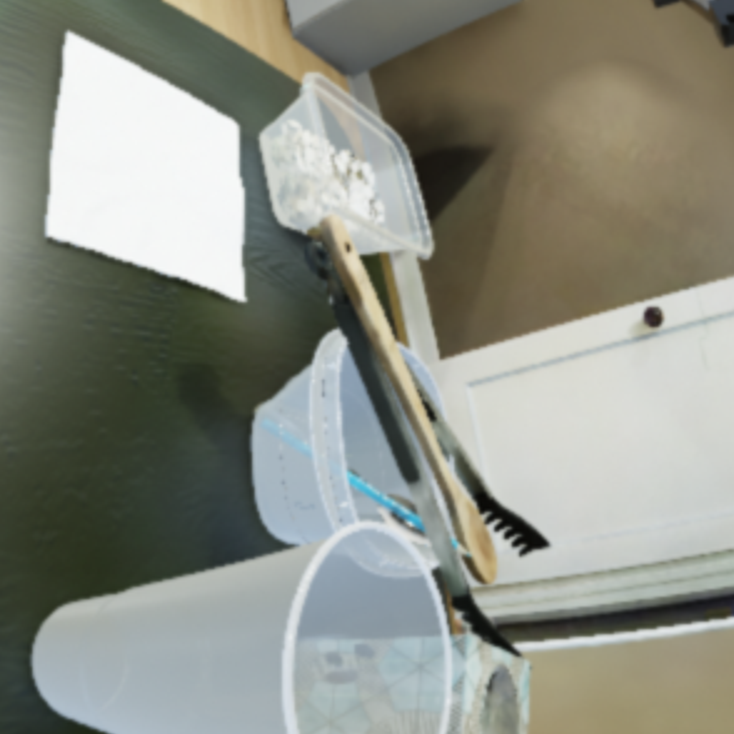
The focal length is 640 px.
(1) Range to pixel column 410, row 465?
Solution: 398 mm.
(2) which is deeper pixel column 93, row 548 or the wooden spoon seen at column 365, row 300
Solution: The wooden spoon seen at column 365, row 300.
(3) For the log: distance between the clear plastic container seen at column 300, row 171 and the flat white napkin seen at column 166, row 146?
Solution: 116 mm.
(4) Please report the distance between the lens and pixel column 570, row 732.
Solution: 757 mm.
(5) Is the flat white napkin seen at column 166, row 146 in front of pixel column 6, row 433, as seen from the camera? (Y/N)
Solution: N.
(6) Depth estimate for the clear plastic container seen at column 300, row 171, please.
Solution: 502 mm.
